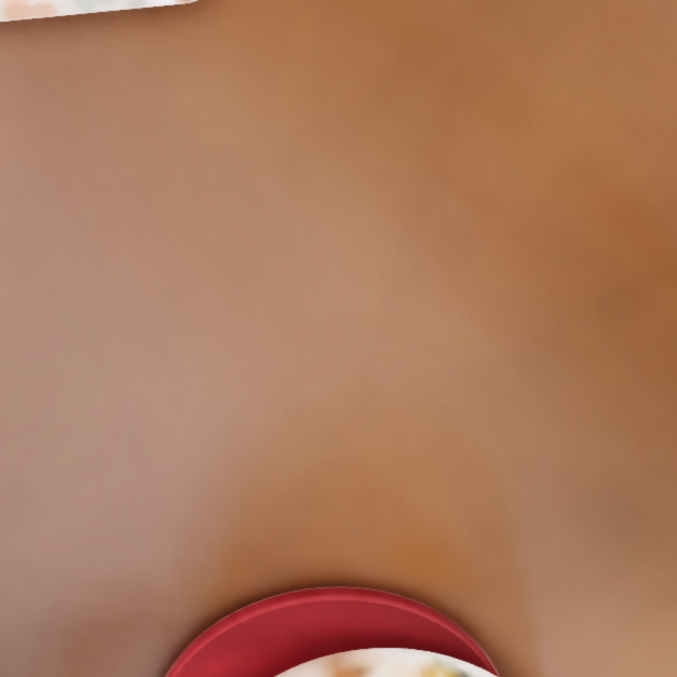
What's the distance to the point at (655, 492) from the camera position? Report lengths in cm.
roughly 31.2 centimetres
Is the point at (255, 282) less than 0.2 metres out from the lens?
no
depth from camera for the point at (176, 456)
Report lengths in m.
roughly 0.297 metres
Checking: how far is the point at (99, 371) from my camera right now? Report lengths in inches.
roughly 11.3 inches
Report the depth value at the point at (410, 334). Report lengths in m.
roughly 0.288 metres
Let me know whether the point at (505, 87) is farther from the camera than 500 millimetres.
no
